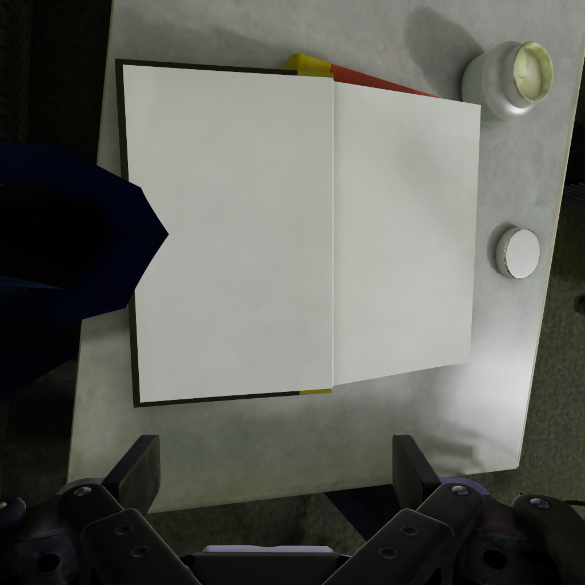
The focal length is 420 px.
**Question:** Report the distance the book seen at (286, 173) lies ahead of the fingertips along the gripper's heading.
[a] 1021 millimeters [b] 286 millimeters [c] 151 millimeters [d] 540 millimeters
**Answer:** [c]

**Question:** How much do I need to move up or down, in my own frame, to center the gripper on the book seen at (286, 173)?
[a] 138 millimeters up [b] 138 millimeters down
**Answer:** [a]

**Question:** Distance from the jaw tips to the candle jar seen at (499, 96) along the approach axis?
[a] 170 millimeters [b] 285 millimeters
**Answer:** [b]

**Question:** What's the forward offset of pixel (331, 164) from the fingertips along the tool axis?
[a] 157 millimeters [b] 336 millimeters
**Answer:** [a]

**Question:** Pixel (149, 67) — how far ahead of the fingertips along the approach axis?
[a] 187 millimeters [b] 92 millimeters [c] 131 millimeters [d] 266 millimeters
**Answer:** [c]

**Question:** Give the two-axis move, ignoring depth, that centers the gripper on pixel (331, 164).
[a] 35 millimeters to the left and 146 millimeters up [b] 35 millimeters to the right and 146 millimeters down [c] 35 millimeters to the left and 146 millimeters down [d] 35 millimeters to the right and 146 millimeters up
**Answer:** [d]

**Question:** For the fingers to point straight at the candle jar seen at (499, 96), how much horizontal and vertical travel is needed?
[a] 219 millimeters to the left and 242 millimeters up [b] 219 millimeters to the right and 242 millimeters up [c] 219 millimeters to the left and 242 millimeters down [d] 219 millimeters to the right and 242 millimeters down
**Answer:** [b]

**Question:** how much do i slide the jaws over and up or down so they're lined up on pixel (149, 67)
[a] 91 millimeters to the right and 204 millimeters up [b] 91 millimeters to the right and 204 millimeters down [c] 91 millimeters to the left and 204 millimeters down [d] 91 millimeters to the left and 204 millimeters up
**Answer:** [d]

